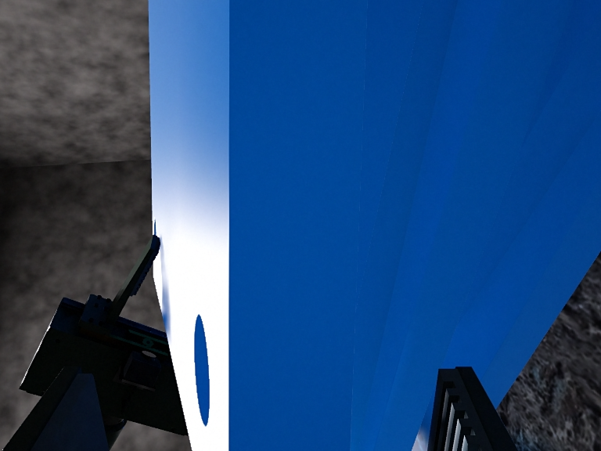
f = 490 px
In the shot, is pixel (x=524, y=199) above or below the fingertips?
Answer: above
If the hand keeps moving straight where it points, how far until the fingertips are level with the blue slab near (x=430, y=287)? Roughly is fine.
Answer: 17 centimetres
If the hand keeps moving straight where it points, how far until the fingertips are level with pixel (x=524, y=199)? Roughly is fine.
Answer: 18 centimetres
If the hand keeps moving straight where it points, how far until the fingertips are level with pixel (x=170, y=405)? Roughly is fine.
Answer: 26 centimetres
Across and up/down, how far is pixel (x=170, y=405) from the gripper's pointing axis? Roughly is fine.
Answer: 11 centimetres left / 24 centimetres down
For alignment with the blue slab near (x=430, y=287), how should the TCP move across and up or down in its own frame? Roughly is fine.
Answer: 8 centimetres right / 7 centimetres down
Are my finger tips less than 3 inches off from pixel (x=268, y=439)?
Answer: yes
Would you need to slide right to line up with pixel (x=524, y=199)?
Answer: yes
